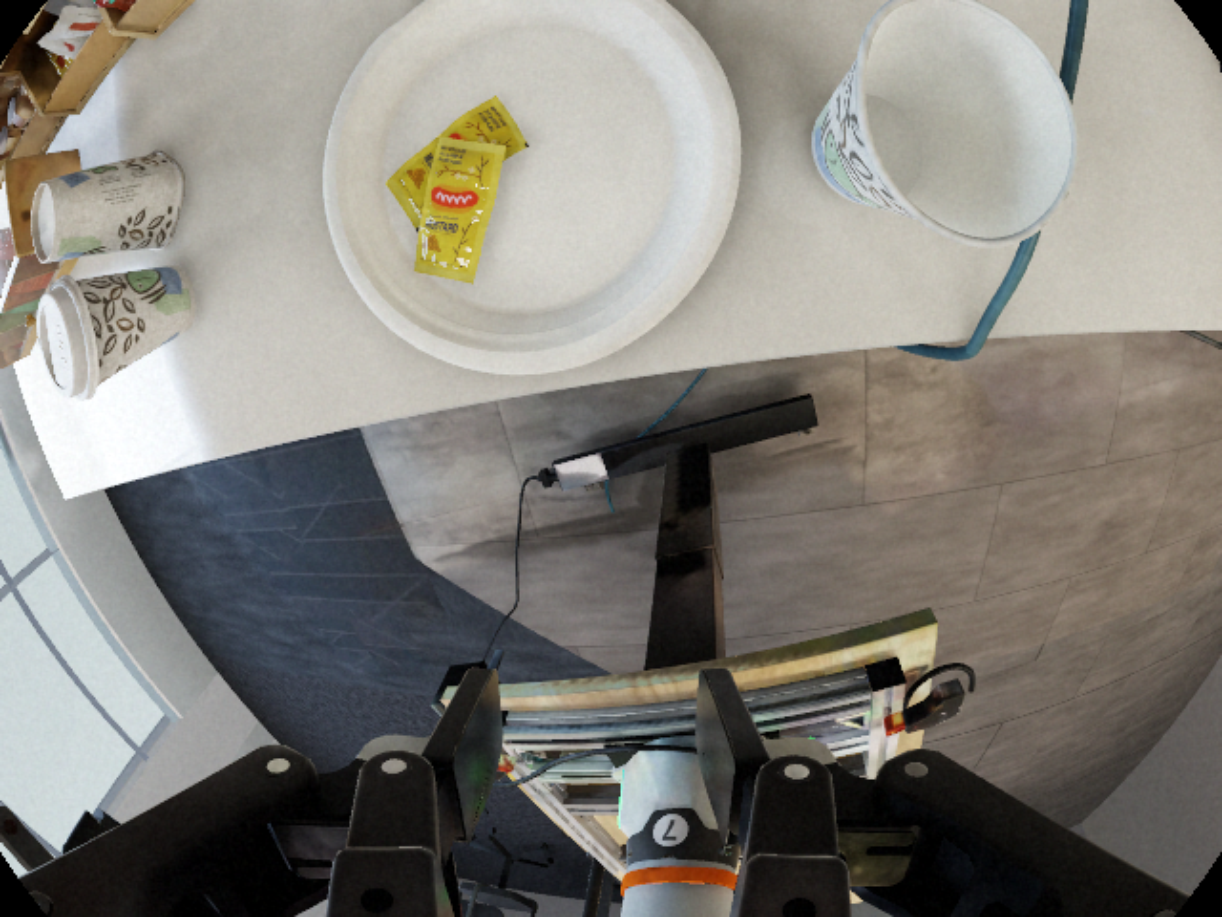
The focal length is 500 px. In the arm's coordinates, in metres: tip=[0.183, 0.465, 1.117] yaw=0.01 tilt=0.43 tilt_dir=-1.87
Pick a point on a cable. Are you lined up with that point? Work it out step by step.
Cable: at (976, 341)
Spot straight below the gripper: (677, 269)
Offset right in the image ≈ 0.181 m
Offset up in the image ≈ 0.059 m (measured parallel to the ground, though from here the point appears below the landing spot)
Image right, in the arm's axes = (cos(yaw), sin(yaw)) = (cos(0.01), sin(0.01)) = (1.000, 0.010)
Image up, in the arm's axes = (-sin(yaw), cos(yaw)) = (-0.010, 1.000)
Move = offset right · image right + offset up · image up = 0.181 · (1.000, 0.010) + 0.059 · (-0.010, 1.000) = (0.180, 0.061) m
Target = tip + move = (0.183, 0.465) + (0.180, 0.061) = (0.363, 0.526) m
Length of the move = √(0.180² + 0.061²) = 0.190 m
Lined up (within 0.02 m)? 0.190 ≥ 0.02, so no
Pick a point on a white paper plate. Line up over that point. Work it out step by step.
White paper plate: at (573, 83)
Spot straight below the gripper: (677, 269)
Offset right in the image ≈ -0.043 m
Offset up in the image ≈ 0.178 m
Image right, in the arm's axes = (cos(yaw), sin(yaw)) = (cos(0.01), sin(0.01)) = (1.000, 0.010)
Image up, in the arm's axes = (-sin(yaw), cos(yaw)) = (-0.010, 1.000)
Move = offset right · image right + offset up · image up = -0.043 · (1.000, 0.010) + 0.178 · (-0.010, 1.000) = (-0.045, 0.178) m
Target = tip + move = (0.183, 0.465) + (-0.045, 0.178) = (0.138, 0.643) m
Length of the move = √((-0.045)² + 0.178²) = 0.184 m
Lined up before moving (within 0.02 m)? 0.184 ≥ 0.02, so no
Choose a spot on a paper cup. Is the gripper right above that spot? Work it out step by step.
Paper cup: at (134, 310)
Spot straight below the gripper: (677, 269)
Offset right in the image ≈ -0.351 m
Offset up in the image ≈ 0.092 m (measured parallel to the ground, though from here the point appears below the landing spot)
Image right, in the arm's axes = (cos(yaw), sin(yaw)) = (cos(0.01), sin(0.01)) = (1.000, 0.010)
Image up, in the arm's axes = (-sin(yaw), cos(yaw)) = (-0.010, 1.000)
Move = offset right · image right + offset up · image up = -0.351 · (1.000, 0.010) + 0.092 · (-0.010, 1.000) = (-0.352, 0.088) m
Target = tip + move = (0.183, 0.465) + (-0.352, 0.088) = (-0.169, 0.553) m
Length of the move = √((-0.352)² + 0.088²) = 0.363 m
Lined up (within 0.02 m)? 0.363 ≥ 0.02, so no
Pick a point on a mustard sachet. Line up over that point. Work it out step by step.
Mustard sachet: at (482, 125)
Spot straight below the gripper: (677, 269)
Offset right in the image ≈ -0.091 m
Offset up in the image ≈ 0.158 m
Image right, in the arm's axes = (cos(yaw), sin(yaw)) = (cos(0.01), sin(0.01)) = (1.000, 0.010)
Image up, in the arm's axes = (-sin(yaw), cos(yaw)) = (-0.010, 1.000)
Move = offset right · image right + offset up · image up = -0.091 · (1.000, 0.010) + 0.158 · (-0.010, 1.000) = (-0.093, 0.157) m
Target = tip + move = (0.183, 0.465) + (-0.093, 0.157) = (0.090, 0.622) m
Length of the move = √((-0.093)² + 0.157²) = 0.182 m
Lined up before moving (within 0.02 m)? 0.182 ≥ 0.02, so no
